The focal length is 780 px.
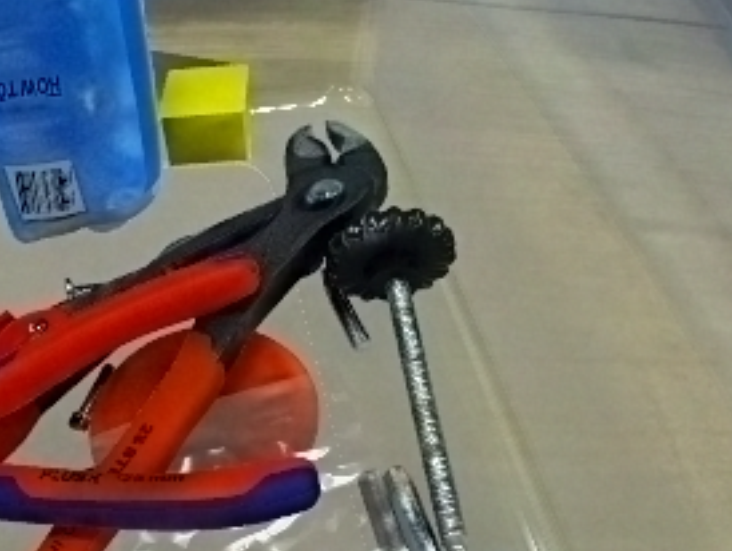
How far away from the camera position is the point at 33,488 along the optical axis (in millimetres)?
152

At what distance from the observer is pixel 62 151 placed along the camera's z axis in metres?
0.229

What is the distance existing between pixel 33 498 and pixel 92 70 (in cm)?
12.2

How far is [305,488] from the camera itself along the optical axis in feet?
0.495

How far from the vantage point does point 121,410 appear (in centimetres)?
19.9

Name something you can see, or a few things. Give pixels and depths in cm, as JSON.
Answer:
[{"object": "red pliers", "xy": [46, 357], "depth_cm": 18.0}, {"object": "small yellow block", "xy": [215, 129], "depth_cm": 27.2}, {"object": "long thumb screw", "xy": [404, 250], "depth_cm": 21.5}, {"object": "blue bottle", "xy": [54, 54], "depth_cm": 20.6}]

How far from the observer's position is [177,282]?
0.635ft

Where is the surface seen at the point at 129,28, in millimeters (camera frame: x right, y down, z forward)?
(-70, -73, 216)

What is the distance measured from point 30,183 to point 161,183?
49mm

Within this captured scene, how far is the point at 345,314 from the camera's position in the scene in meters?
0.224

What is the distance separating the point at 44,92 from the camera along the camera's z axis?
8.37 inches

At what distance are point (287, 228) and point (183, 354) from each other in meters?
0.051

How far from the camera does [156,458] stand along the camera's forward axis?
17.0 centimetres

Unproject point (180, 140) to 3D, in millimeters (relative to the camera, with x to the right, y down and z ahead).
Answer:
(-67, -49, 274)

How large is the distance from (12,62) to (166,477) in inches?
5.04
